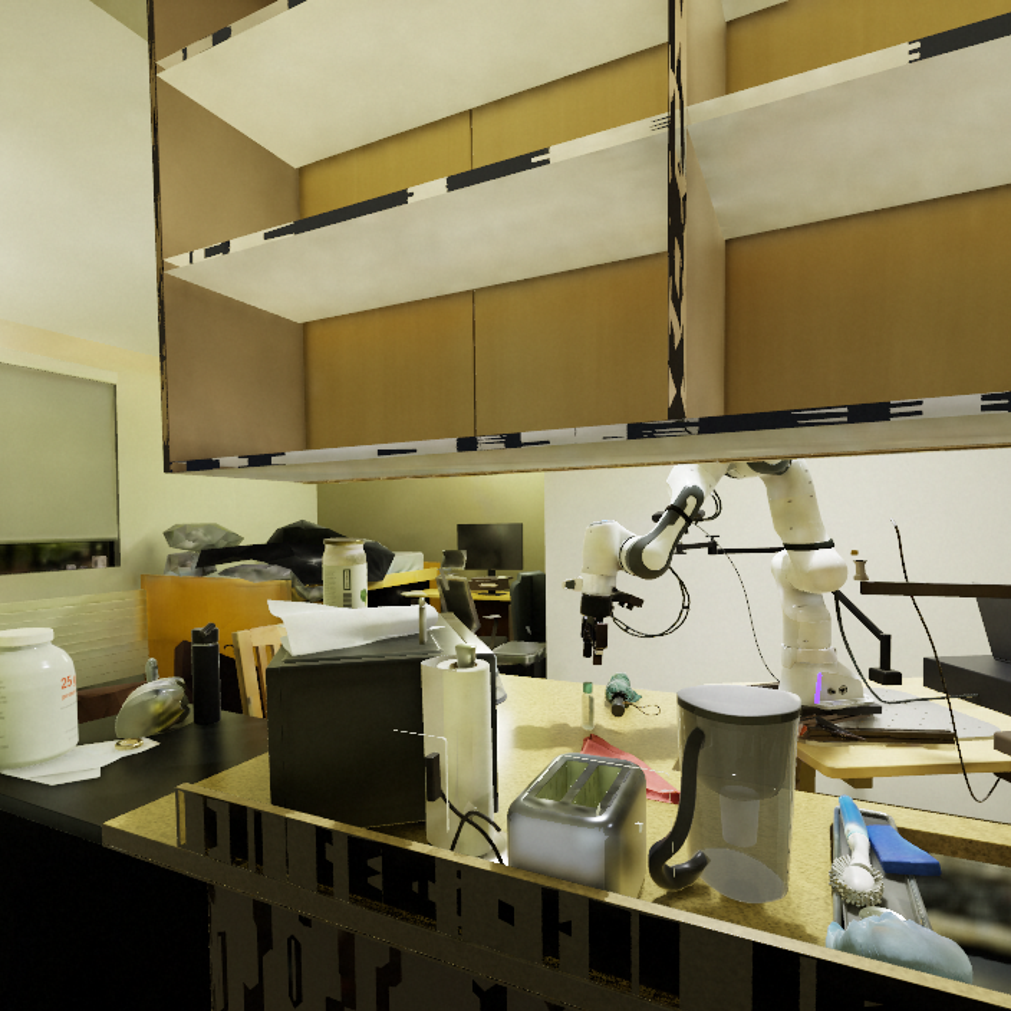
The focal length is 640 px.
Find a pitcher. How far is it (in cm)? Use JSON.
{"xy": [746, 776], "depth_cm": 84.0}
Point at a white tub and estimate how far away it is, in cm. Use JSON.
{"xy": [25, 677], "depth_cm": 141.2}
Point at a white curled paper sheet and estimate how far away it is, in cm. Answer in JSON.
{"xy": [331, 621], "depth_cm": 111.9}
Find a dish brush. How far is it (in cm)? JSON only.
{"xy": [866, 889], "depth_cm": 84.7}
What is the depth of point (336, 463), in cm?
87.3
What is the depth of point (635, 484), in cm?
328.2
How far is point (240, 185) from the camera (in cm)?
110.5
